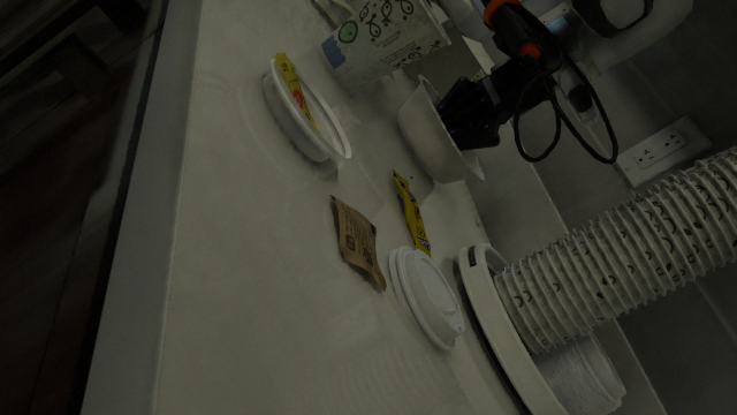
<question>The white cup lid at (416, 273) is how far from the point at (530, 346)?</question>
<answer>I'd say 21 centimeters.</answer>
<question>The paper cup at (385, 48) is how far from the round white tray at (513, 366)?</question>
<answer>I'd say 32 centimeters.</answer>
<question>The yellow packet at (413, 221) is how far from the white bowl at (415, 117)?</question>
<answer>I'd say 23 centimeters.</answer>
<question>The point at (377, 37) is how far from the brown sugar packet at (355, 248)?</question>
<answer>I'd say 29 centimeters.</answer>
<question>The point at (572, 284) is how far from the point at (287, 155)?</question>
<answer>I'd say 32 centimeters.</answer>
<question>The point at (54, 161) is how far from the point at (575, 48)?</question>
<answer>I'd say 57 centimeters.</answer>
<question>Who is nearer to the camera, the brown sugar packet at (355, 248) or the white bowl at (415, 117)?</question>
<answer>The closer one is the brown sugar packet.</answer>
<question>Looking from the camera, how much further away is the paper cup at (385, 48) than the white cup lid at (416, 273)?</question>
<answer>Looks like 17 centimeters.</answer>
